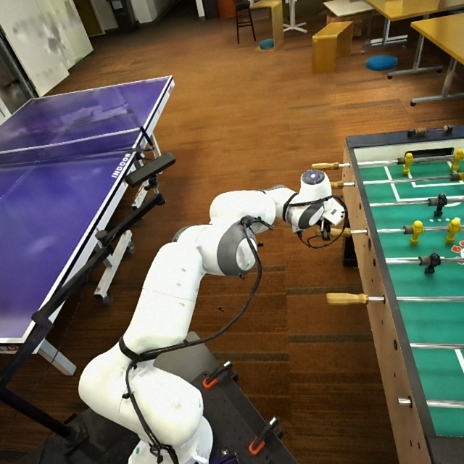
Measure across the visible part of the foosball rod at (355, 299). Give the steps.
Real span: about 17.2 cm
Edges: (326, 299), (384, 299)
Span in pixels = 384 - 326 = 58 px
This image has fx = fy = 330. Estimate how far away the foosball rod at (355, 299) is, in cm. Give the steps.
Depth = focal length * real span / span in pixels = 330 * 17.2 / 58 = 97.9 cm
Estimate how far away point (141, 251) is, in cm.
257.3
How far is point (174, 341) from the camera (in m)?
0.62
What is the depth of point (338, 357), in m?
1.73
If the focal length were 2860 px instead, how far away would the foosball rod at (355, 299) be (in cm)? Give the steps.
Depth = focal length * real span / span in pixels = 2860 * 17.2 / 58 = 848.1 cm
